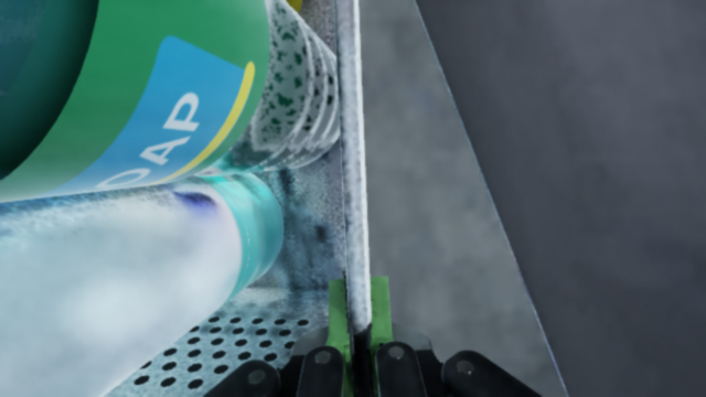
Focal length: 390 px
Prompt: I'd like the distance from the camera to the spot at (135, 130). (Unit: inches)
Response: 2.8 in

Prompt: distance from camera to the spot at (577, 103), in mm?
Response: 185 mm

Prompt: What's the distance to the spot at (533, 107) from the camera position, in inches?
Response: 9.2 in

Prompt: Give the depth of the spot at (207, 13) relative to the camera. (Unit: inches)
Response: 3.0 in

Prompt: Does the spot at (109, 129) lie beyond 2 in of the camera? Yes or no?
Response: yes

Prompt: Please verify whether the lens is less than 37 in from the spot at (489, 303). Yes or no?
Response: yes

